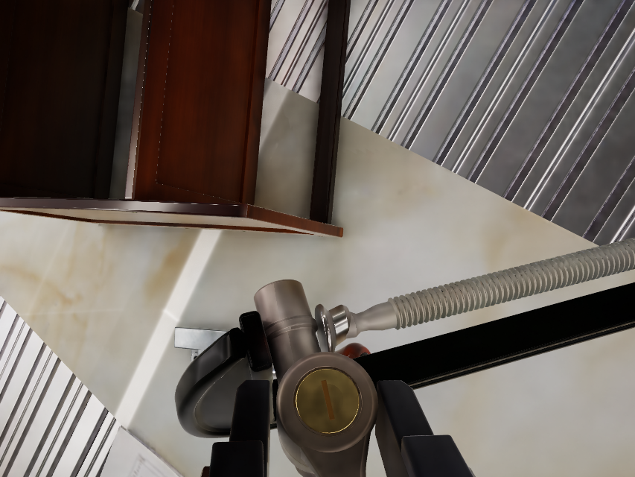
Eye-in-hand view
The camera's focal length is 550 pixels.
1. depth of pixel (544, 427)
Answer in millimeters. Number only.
516
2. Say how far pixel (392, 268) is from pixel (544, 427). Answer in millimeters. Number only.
205
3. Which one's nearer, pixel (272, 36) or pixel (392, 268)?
pixel (392, 268)
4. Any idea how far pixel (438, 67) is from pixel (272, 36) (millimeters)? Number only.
219
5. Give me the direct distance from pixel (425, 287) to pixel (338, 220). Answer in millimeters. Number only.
123
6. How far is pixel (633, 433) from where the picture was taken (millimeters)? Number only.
485
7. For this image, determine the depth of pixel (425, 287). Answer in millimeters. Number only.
574
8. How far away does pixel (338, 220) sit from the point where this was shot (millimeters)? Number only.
623
